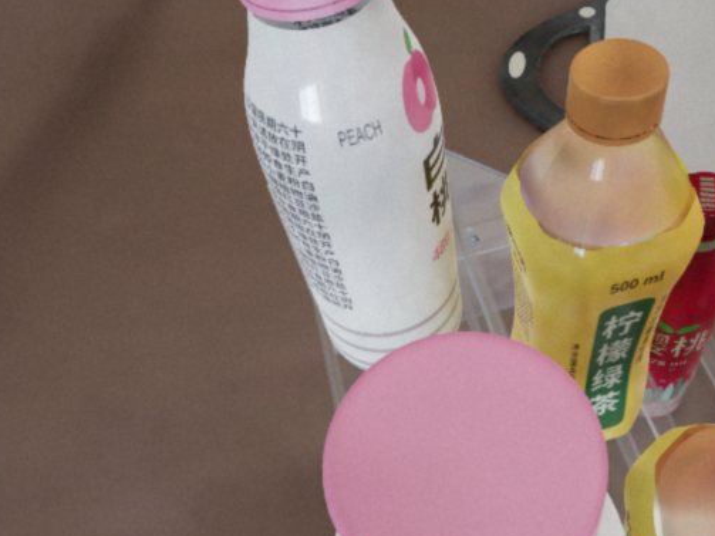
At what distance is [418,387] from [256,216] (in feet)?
1.692

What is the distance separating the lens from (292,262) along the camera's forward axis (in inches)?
22.61

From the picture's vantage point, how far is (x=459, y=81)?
0.662 meters

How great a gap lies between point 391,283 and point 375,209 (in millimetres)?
41

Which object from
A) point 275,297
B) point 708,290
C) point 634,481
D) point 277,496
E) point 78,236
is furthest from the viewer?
point 78,236

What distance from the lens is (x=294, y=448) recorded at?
1.587 ft

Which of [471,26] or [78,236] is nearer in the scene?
[78,236]

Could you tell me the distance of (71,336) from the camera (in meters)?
0.569

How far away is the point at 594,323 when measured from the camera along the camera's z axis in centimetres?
26.6

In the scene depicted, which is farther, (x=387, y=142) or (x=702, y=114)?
(x=702, y=114)

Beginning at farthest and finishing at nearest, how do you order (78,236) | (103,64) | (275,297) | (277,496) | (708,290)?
(103,64), (78,236), (275,297), (277,496), (708,290)

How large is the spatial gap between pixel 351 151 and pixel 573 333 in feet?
0.389

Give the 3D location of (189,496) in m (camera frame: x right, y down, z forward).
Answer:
(-0.106, 0.146, 0.478)

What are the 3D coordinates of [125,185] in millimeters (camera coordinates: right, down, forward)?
(-199, -71, 655)

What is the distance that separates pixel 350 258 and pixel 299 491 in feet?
0.865

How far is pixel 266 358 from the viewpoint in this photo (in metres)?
0.528

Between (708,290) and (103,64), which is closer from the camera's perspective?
(708,290)

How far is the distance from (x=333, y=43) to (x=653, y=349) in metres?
0.269

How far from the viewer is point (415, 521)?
9.3 centimetres

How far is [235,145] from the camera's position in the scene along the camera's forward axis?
66.1cm

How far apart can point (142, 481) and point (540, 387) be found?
441mm

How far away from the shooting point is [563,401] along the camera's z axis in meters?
0.098

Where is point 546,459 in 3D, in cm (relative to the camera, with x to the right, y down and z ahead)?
(2.5, 2.5, 9.4)
